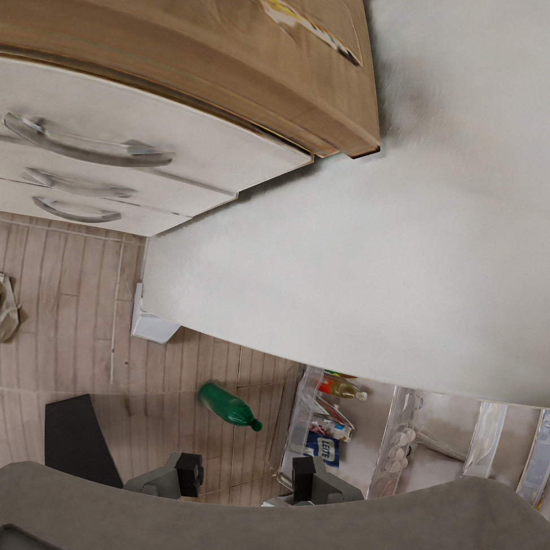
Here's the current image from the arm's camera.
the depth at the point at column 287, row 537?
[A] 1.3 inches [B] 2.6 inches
[B]

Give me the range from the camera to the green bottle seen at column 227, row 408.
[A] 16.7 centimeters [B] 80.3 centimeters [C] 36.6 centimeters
[B]

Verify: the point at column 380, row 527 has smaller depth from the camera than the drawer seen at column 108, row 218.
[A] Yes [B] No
[A]

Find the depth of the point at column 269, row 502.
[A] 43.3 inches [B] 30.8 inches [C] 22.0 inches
[A]

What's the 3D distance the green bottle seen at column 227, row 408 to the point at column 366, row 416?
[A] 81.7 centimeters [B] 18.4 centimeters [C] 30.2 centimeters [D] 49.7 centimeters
[D]

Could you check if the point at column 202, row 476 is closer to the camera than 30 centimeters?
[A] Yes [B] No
[A]

